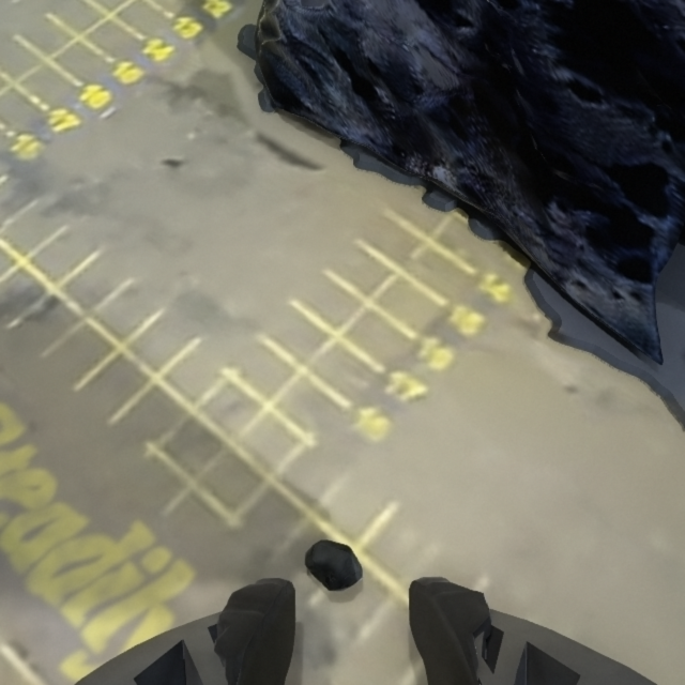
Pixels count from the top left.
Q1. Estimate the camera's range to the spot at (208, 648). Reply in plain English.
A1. The scene depth at the spot at (208, 648) is 8.8cm.

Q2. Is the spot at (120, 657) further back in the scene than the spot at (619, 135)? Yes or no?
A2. No.

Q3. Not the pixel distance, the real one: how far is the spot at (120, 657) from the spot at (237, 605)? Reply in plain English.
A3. The vector from the spot at (120, 657) to the spot at (237, 605) has a length of 1.8cm.

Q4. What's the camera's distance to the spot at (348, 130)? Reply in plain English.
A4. Along the camera's viewing axis, the spot at (348, 130) is 16.8cm out.

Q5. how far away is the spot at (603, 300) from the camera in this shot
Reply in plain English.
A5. In camera coordinates, the spot at (603, 300) has a depth of 15.0cm.

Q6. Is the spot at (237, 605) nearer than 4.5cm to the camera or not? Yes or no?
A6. No.

